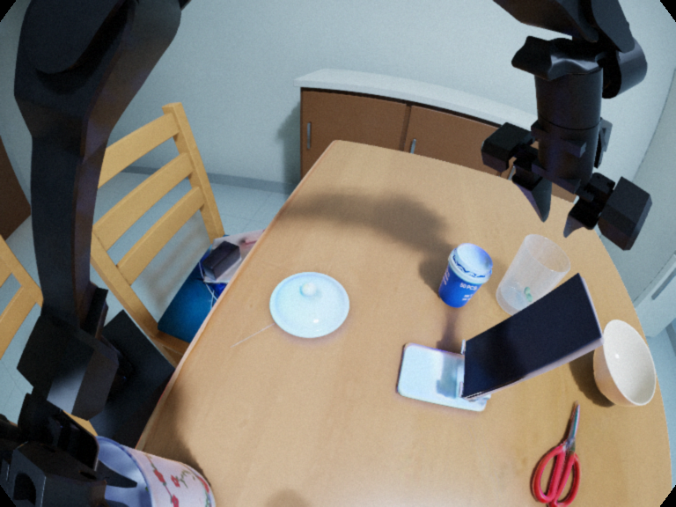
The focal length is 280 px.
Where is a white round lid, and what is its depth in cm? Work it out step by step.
Location: (294, 312)
Edges: (269, 304), (349, 304)
Size in the image = 349 − 269 = 80 px
Real size ≈ 10.1 cm
Depth = focal length × real size / size in the image = 280 × 10.1 / 80 = 35.4 cm
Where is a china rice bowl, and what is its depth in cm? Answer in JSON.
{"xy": [631, 375], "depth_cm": 23.9}
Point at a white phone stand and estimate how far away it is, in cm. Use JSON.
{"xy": [438, 371], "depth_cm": 29.0}
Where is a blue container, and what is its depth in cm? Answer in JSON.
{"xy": [455, 288], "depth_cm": 34.0}
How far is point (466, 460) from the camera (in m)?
0.218
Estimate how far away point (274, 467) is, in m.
0.212
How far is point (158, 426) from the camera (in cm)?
22.1
